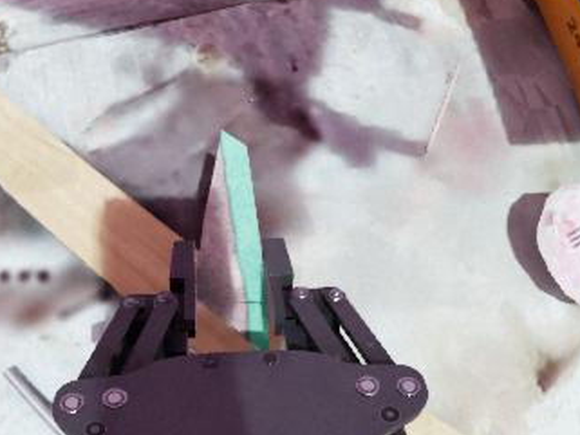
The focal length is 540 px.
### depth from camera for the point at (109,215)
238mm.

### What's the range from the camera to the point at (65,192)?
237mm.

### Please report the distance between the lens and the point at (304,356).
136mm.

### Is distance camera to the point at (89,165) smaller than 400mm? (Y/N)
Y.

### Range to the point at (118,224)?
237mm.

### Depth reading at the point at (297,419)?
120mm.

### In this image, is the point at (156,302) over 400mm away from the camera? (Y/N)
N.

